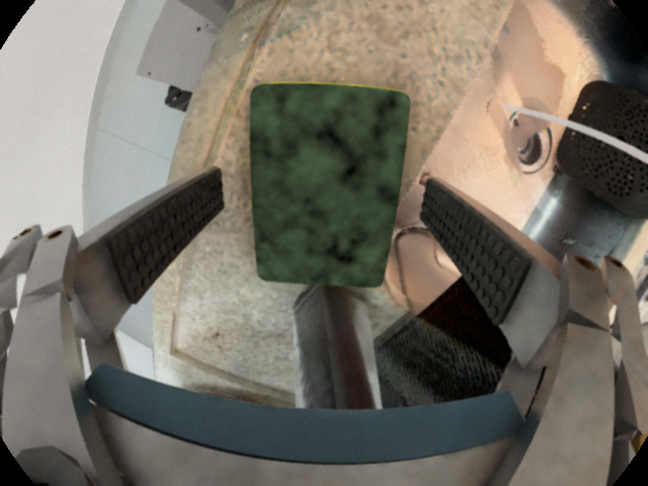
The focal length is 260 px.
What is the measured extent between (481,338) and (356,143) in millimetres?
119

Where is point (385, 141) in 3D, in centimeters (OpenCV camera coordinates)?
(2.7, -4.4, 10.5)

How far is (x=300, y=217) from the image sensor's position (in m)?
0.12

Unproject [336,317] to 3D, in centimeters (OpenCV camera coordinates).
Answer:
(0.7, 4.1, 14.0)

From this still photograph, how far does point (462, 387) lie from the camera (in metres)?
0.11

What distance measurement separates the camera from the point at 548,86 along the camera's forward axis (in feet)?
0.70

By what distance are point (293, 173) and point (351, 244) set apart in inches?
1.78

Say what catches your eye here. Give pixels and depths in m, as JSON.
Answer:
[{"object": "black perforated tray", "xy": [564, 157], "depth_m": 0.240}]

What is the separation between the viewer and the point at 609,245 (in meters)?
0.18

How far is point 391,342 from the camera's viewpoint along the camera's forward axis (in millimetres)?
178

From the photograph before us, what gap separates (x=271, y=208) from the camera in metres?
0.12

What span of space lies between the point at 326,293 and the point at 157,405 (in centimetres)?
13.7

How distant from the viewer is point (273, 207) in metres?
0.12

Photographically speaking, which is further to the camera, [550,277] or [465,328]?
[465,328]

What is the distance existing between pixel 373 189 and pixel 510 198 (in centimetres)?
30.3

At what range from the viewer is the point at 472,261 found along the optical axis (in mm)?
69

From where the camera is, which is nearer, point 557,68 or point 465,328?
point 465,328

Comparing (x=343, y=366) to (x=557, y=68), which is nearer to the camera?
(x=343, y=366)
